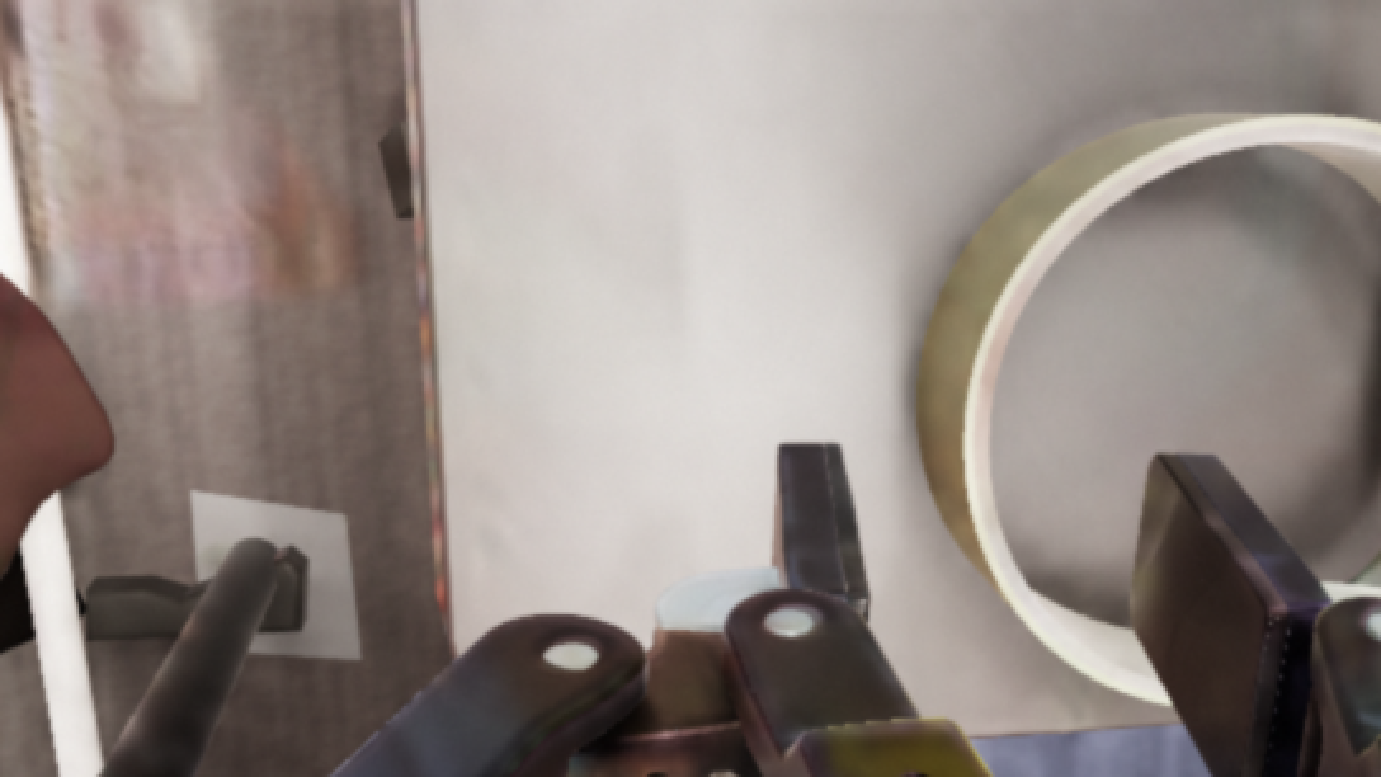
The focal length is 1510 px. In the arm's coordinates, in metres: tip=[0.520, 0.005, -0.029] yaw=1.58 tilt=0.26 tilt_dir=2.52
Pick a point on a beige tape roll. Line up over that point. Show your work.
Beige tape roll: at (1059, 204)
Going straight down, the gripper lands at: (856, 437)
Error right in the image ≈ 0.019 m
Error up in the image ≈ 0.036 m
Image right, in the arm's axes = (cos(yaw), sin(yaw)) = (cos(1.58), sin(1.58)) = (-0.009, 1.000)
Image up, in the arm's axes = (-sin(yaw), cos(yaw)) = (-1.000, -0.009)
Move = error right · image right + error up · image up = 0.019 · (-0.009, 1.000) + 0.036 · (-1.000, -0.009) = (-0.036, 0.019) m
Target = tip + move = (0.520, 0.005) + (-0.036, 0.019) = (0.484, 0.024) m
Length of the move = √((-0.036)² + 0.019²) = 0.041 m
Lined up to begin with (within 0.02 m)? 0.041 ≥ 0.02, so no
